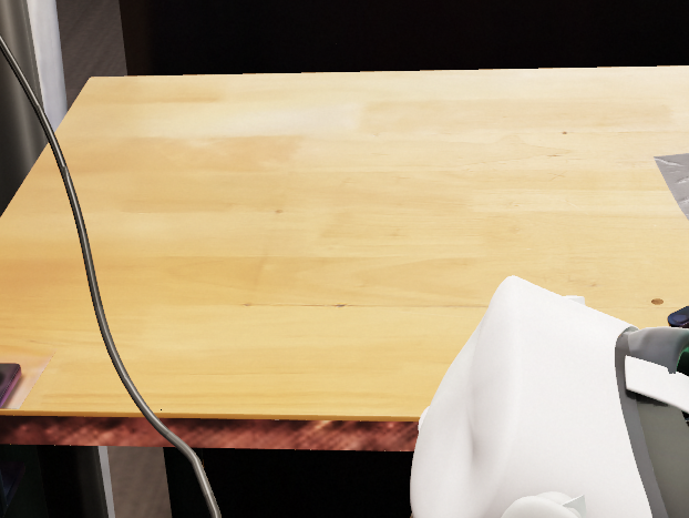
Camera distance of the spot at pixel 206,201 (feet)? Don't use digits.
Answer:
Five feet.
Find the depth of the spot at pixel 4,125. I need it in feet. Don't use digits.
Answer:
Five feet.
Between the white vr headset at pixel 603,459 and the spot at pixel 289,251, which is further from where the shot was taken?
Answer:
The spot at pixel 289,251.
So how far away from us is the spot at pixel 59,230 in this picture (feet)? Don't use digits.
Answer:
Five feet.
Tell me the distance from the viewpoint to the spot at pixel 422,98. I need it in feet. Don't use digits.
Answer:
Five feet.
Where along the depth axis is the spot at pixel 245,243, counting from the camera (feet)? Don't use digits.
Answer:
Four feet.
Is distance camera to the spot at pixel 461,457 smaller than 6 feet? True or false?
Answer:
True.
